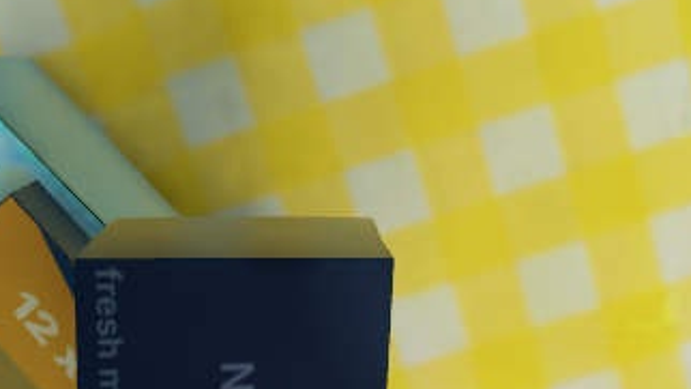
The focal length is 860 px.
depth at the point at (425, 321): 35.3 cm
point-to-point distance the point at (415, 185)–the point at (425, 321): 5.5 cm
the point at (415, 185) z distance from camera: 34.4 cm
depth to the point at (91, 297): 12.6 cm
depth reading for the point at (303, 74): 33.4 cm
